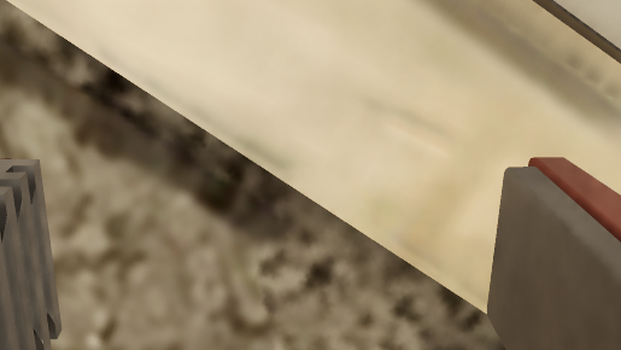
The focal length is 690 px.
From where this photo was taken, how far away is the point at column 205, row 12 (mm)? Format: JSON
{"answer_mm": 115}

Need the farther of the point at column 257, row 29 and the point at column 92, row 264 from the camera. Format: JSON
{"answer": "point at column 92, row 264"}

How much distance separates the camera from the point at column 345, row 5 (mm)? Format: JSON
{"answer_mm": 115}

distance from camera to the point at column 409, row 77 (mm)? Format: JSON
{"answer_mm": 118}

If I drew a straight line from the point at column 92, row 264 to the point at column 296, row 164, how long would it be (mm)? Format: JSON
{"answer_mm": 53}

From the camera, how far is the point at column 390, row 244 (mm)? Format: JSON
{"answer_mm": 123}

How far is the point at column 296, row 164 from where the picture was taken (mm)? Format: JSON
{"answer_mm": 120}

